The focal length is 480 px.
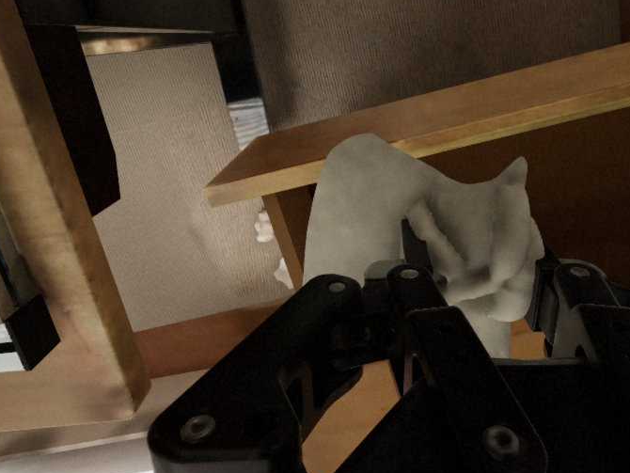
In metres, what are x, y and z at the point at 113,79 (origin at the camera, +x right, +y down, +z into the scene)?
(-0.422, -0.336, 1.076)

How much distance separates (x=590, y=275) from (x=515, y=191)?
0.099 feet

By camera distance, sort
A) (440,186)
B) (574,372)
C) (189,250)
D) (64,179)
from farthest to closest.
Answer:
(189,250) > (64,179) > (440,186) > (574,372)

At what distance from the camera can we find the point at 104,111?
3.630 feet

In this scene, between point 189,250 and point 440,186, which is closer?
point 440,186

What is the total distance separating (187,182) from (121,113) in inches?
7.84

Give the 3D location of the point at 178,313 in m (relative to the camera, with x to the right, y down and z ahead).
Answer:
(-0.341, 0.195, 1.297)

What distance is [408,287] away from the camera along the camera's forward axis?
4.46 inches

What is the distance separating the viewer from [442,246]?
0.468ft

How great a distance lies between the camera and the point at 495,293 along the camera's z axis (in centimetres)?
14.7

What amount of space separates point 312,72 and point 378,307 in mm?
972

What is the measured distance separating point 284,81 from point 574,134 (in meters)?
0.680

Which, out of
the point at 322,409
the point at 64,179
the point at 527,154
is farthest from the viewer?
the point at 527,154

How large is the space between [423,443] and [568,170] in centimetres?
51.9

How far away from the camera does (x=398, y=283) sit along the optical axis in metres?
0.115

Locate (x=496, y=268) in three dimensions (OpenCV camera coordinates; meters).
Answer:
(0.053, 0.009, 0.134)

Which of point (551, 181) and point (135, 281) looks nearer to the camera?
point (551, 181)

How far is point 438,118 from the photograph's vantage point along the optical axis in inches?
14.42

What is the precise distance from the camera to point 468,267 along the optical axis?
146mm

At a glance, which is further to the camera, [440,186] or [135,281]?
[135,281]

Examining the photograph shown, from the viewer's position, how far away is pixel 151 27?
52.4 centimetres

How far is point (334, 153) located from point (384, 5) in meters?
0.908

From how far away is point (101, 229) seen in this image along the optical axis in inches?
48.21
